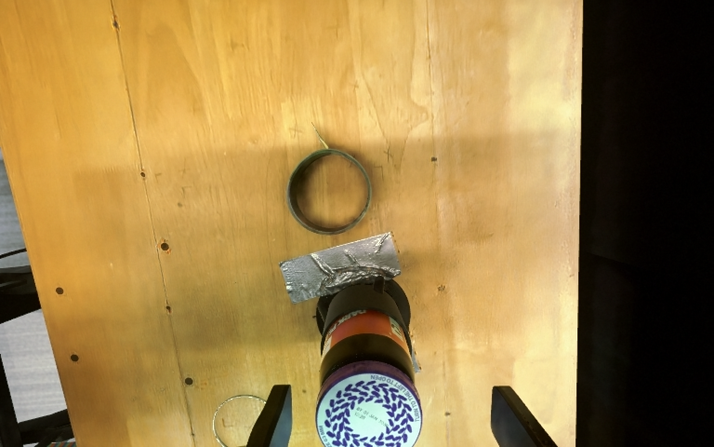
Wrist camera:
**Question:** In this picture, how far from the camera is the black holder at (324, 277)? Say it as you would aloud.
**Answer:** two hundred eighty-eight millimetres

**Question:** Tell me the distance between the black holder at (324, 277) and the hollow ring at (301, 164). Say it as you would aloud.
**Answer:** one hundred twenty-three millimetres

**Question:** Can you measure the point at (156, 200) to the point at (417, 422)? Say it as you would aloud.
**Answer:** three hundred eleven millimetres

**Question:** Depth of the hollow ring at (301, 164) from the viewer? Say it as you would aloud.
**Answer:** two hundred forty-five millimetres

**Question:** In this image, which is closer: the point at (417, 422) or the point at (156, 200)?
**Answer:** the point at (417, 422)

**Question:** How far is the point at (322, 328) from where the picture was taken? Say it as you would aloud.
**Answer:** two hundred ninety-three millimetres

